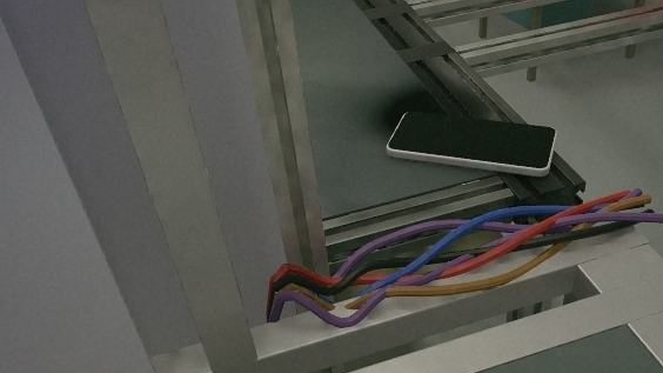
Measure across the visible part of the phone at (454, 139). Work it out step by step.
True size ≈ 14.0 cm
Edge pixels: (393, 131), (553, 153)
Size in pixels = √((553 − 393)² + (153 − 131)²) = 162 px
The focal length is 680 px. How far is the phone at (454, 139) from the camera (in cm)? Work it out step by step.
Depth = focal length × true size / size in pixels = 680 × 14.0 / 162 = 58.8 cm
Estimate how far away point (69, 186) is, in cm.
31.6
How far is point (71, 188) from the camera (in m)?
0.317
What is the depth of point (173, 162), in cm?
33.1
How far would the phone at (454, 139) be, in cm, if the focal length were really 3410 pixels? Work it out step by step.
Depth = focal length × true size / size in pixels = 3410 × 14.0 / 162 = 294.7 cm
